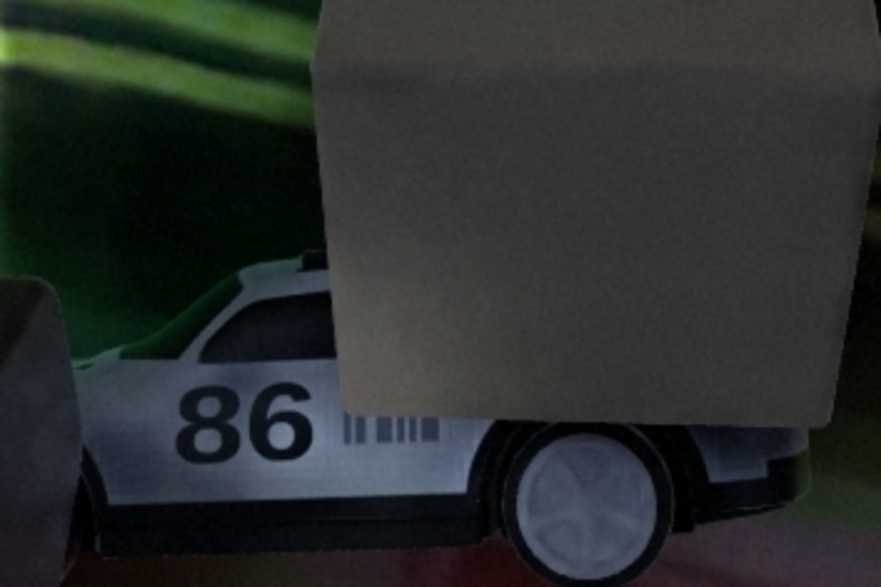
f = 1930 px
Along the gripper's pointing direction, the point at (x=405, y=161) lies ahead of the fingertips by 9 millimetres.
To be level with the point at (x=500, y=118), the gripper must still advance 8 millimetres.
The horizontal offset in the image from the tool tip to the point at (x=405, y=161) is 10 millimetres left.
